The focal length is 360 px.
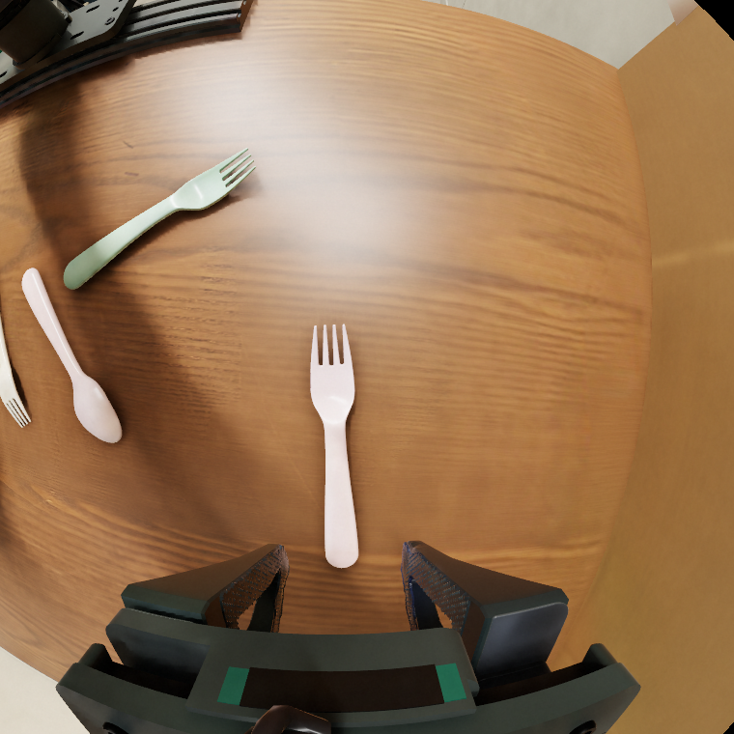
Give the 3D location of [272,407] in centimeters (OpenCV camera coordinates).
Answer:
(-5.7, 2.4, 21.0)

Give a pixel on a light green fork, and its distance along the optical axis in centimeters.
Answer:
(210, 187), 19.3 centimeters

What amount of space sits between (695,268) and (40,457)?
1.735 ft

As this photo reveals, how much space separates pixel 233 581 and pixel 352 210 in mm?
201

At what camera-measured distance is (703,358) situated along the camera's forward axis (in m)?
0.170

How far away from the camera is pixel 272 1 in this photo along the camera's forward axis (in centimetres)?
18.4

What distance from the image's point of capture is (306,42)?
0.191 m

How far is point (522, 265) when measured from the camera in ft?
0.705

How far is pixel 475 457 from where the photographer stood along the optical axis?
0.729 feet

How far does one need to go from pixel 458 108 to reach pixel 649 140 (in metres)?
0.180

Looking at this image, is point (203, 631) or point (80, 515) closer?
point (203, 631)

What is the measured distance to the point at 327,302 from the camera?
208 mm

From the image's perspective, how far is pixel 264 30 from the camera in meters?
0.187

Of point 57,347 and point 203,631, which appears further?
point 57,347

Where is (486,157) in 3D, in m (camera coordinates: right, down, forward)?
(0.084, -0.143, 0.208)

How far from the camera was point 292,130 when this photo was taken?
0.648 feet

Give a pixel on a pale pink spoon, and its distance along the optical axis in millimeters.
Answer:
[95, 418], 190 millimeters

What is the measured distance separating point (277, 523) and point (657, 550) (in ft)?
0.933

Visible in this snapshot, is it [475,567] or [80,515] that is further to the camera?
[80,515]
